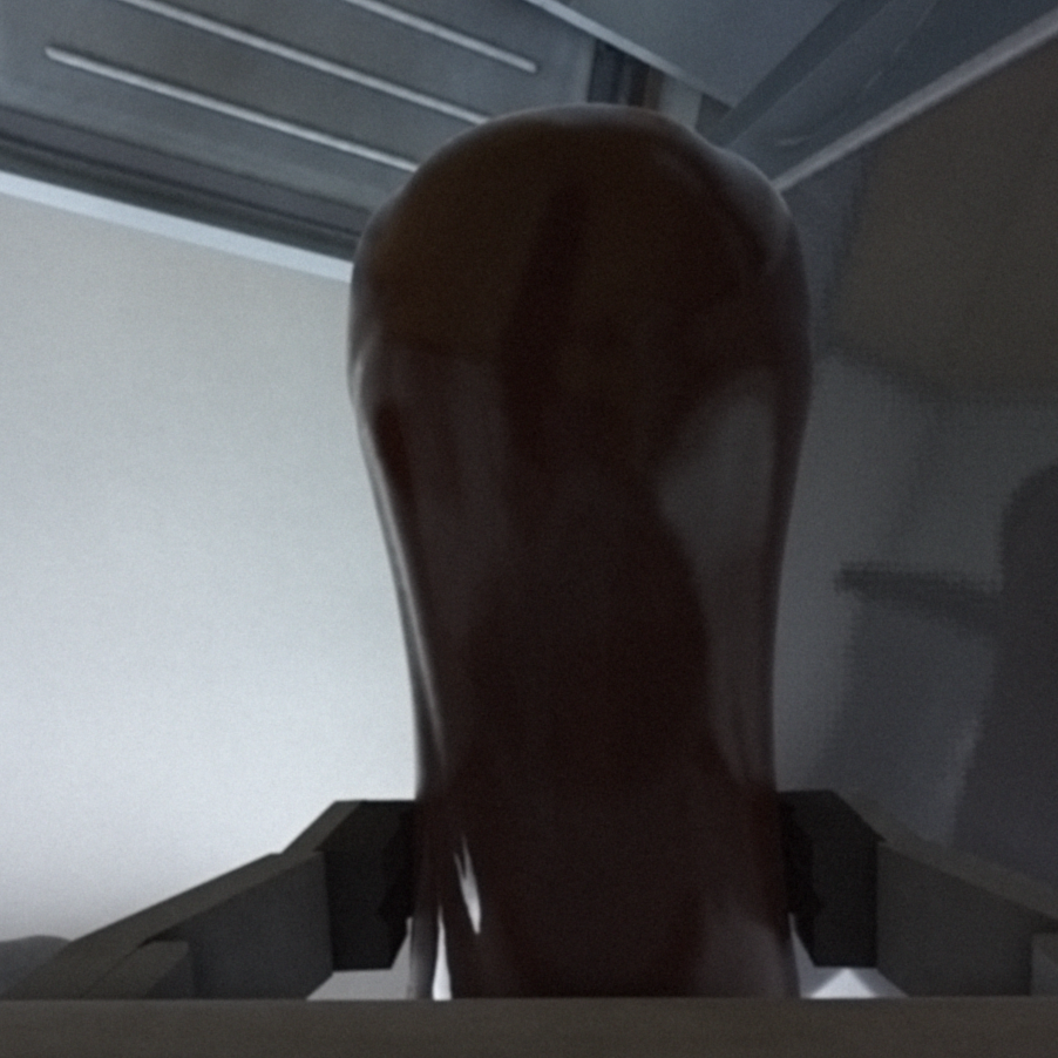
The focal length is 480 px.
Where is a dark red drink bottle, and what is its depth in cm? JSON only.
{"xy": [594, 574], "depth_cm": 4.8}
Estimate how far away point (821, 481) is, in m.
0.152
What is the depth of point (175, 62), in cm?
37.1
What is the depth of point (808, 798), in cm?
7.5
